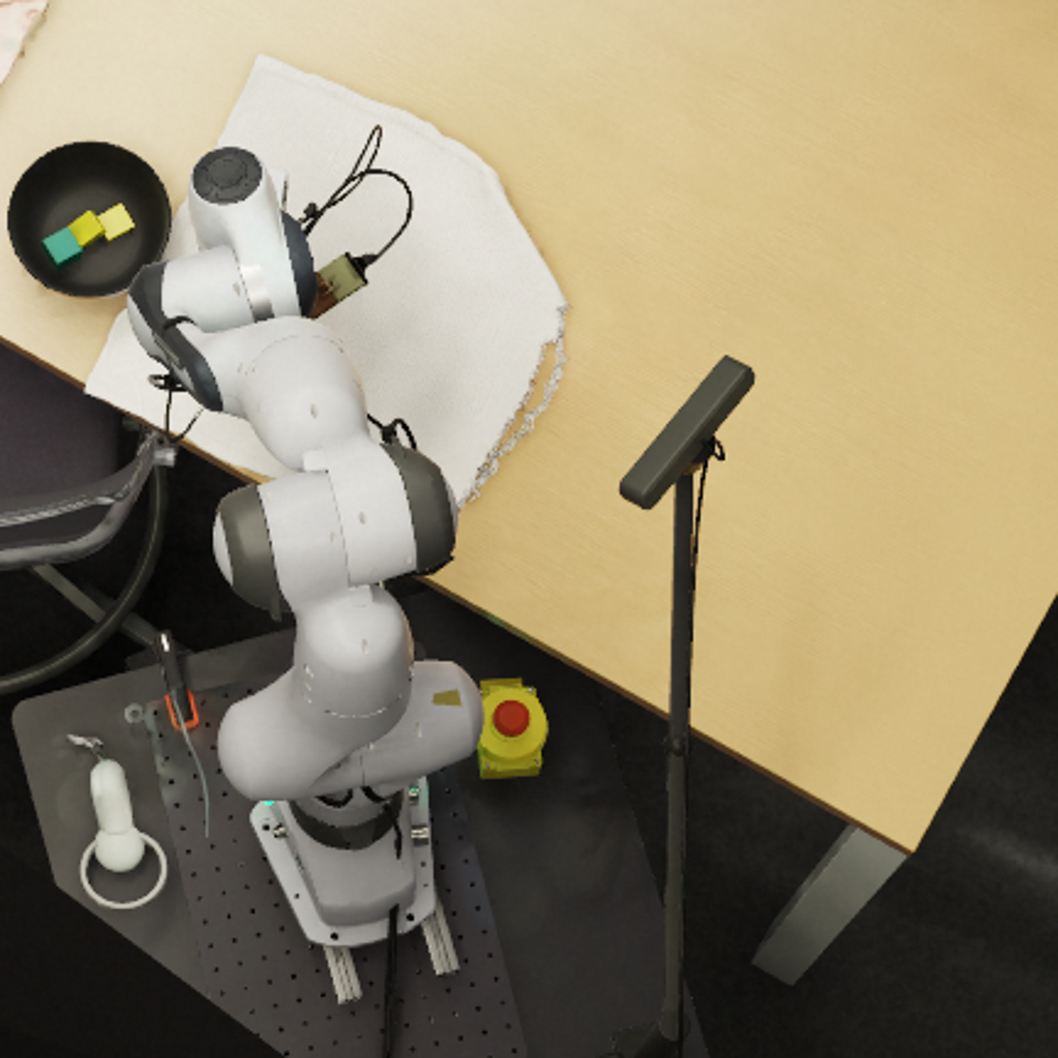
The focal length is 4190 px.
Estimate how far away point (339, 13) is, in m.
4.497
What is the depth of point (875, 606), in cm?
433.5
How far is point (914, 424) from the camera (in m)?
4.382
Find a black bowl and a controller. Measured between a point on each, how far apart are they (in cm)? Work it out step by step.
Black bowl: pixel (52, 199), depth ≈ 444.0 cm
Controller: pixel (106, 789), depth ≈ 436.3 cm
Gap across the image ≈ 62.3 cm
Depth gap = 444.0 − 436.3 = 7.7 cm
Straight-line distance = √(gap across the image² + depth gap²) = √(62.3² + 7.7²) = 62.8 cm
